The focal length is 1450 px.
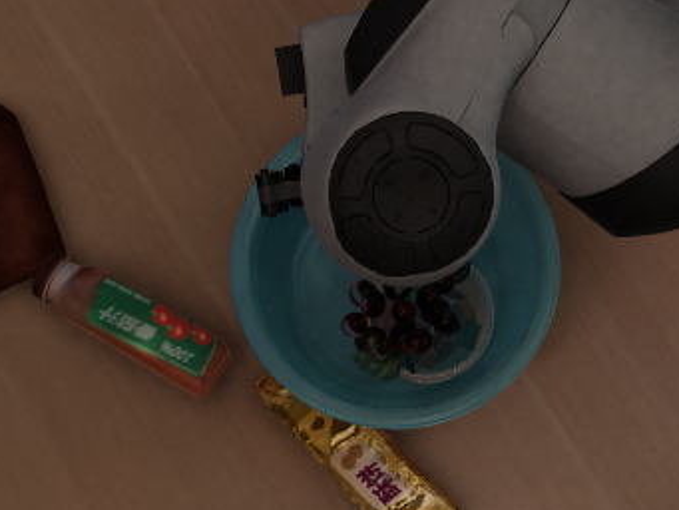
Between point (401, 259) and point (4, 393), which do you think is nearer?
point (401, 259)

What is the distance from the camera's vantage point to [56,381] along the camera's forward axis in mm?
1057

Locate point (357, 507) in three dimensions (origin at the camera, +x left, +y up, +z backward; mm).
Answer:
(-13, -180, -1030)

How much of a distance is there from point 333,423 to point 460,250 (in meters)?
0.43

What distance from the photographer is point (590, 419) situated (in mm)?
1044

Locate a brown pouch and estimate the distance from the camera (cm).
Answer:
(0,210), 107.8 cm

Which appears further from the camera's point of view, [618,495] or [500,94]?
[618,495]

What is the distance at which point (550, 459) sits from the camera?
3.401 ft

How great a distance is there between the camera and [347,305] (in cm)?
106.4

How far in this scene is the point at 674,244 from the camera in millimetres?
1076

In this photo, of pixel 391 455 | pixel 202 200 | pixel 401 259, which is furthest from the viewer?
pixel 202 200

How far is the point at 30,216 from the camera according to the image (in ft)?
3.54

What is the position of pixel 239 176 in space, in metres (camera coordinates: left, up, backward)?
(0.075, 0.059, -1.095)

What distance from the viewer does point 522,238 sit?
102.2cm

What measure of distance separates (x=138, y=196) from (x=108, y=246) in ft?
0.14

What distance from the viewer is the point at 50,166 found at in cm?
109.9

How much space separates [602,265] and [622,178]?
43.6 centimetres

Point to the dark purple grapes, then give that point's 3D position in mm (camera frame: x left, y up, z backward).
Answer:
(373,359), at (-23, -70, -975)

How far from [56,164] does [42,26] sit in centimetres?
11.1
